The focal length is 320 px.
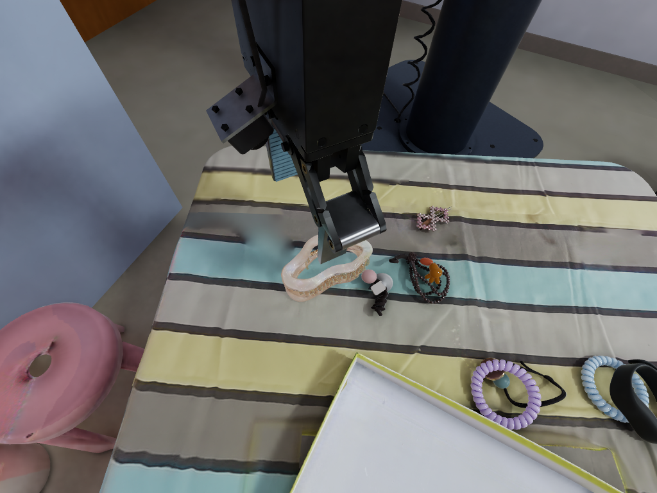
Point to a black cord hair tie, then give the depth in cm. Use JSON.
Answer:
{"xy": [496, 377], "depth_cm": 28.9}

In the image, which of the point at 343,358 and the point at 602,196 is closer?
the point at 343,358

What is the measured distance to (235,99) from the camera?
174mm

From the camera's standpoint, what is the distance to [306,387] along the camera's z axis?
29.1cm

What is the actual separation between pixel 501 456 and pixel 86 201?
0.852 m

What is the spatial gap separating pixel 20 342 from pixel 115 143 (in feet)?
1.414

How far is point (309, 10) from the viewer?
104 millimetres

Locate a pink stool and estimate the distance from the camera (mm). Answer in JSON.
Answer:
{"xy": [38, 414], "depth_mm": 503}

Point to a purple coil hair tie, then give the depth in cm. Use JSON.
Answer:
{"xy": [535, 398], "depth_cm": 27.5}

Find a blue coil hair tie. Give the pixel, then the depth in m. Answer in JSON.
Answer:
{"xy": [589, 369], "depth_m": 0.299}

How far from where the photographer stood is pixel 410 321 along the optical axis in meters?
0.327

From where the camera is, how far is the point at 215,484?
0.828 ft

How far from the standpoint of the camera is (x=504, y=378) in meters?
0.288

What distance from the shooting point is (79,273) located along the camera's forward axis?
2.507 feet

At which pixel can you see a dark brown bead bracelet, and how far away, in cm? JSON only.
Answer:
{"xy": [434, 270], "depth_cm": 33.1}

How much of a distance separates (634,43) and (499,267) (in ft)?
5.863

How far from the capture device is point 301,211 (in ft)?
1.283

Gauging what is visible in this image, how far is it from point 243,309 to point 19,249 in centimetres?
59.1

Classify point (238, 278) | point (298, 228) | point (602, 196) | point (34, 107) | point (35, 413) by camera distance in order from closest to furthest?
point (238, 278), point (298, 228), point (602, 196), point (35, 413), point (34, 107)

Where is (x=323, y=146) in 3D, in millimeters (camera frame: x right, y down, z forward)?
(-2, -49, 158)

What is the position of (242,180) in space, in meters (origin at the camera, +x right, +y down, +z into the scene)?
(-0.110, -0.084, 0.412)

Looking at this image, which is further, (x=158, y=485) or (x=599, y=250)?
(x=599, y=250)

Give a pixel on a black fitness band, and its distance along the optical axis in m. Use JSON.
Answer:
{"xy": [636, 419], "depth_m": 0.269}
